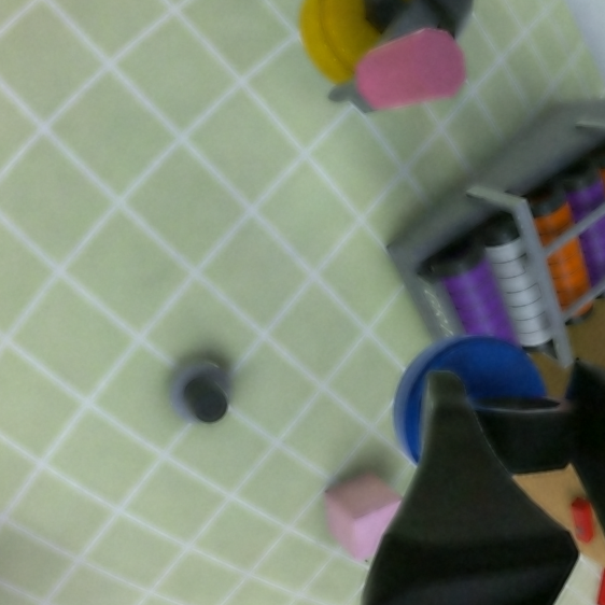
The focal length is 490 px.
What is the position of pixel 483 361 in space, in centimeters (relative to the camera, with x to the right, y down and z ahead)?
(5.0, 1.6, 12.7)

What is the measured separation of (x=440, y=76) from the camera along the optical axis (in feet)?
0.304

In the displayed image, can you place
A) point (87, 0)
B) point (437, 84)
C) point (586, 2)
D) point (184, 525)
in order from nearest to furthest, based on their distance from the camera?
point (437, 84) < point (87, 0) < point (184, 525) < point (586, 2)

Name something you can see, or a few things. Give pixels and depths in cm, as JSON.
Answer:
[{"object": "grey knob", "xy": [190, 392], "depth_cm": 21.0}, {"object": "rack", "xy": [551, 143], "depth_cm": 26.1}, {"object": "purple ribbed cylinder", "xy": [488, 304], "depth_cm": 24.1}]

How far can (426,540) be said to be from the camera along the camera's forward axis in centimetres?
4.9

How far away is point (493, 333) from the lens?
0.248 metres

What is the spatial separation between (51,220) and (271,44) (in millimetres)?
131

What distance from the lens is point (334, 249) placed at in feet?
0.823

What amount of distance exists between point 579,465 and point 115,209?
0.194 m

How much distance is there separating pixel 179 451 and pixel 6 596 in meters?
0.135

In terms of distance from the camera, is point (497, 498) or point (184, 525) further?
point (184, 525)

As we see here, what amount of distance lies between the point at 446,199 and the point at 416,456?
18.4cm

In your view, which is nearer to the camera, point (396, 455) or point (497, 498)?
point (497, 498)

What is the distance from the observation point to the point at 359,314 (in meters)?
0.265

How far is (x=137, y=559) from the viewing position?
0.759 feet

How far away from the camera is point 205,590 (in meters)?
0.254

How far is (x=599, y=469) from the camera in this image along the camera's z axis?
9.4 centimetres

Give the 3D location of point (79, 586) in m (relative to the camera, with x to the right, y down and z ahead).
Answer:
(-0.123, 0.154, 0.218)
